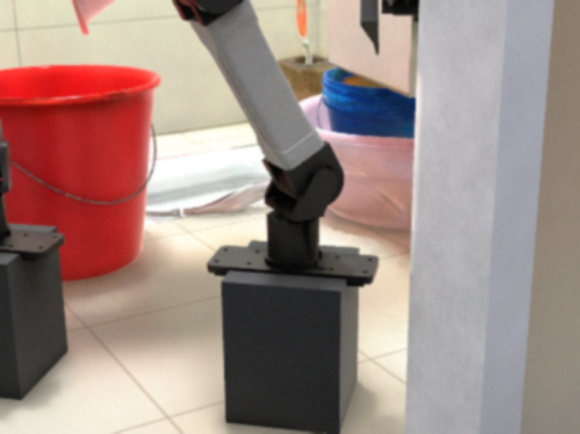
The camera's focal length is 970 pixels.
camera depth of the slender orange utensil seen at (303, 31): 2.4 m
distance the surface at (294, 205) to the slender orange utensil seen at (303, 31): 1.3 m
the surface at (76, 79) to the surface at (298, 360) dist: 0.9 m
